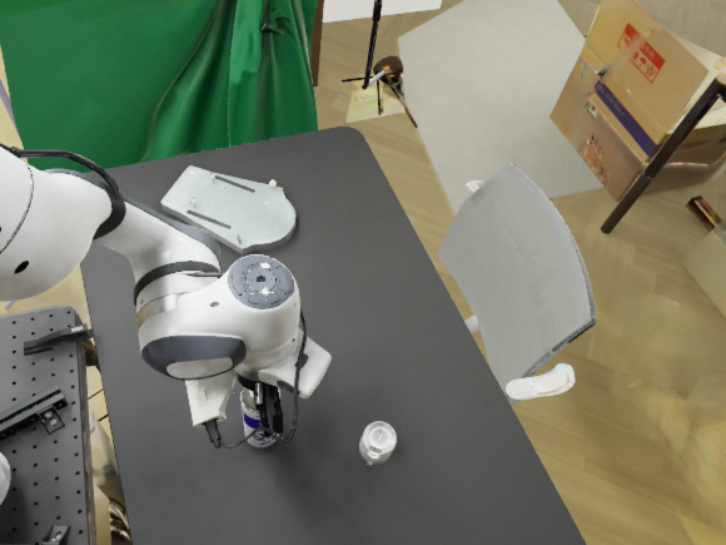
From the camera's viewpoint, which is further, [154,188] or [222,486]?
[154,188]

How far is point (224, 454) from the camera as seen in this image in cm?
101.8

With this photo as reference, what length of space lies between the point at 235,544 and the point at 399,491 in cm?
27.7

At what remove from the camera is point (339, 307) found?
120.4 cm

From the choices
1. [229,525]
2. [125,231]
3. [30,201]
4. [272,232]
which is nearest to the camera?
[30,201]

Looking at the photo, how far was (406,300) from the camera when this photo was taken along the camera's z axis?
123.4 cm

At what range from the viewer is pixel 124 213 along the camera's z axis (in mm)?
600

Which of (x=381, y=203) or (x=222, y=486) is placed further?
(x=381, y=203)

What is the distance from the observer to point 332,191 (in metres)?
1.37

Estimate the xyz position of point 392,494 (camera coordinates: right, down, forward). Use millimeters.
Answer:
(50, 375, 1015)

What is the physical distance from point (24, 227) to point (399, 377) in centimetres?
79.8

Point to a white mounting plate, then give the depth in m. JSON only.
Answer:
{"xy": [268, 221], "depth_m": 1.275}

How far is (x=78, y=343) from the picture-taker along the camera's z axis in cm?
108.8

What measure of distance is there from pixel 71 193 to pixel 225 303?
0.18 metres

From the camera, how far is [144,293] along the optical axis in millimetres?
661

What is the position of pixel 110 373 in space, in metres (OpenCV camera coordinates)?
(-0.447, 0.180, 1.071)

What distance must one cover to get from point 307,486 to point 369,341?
0.976ft

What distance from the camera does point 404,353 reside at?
116.5cm
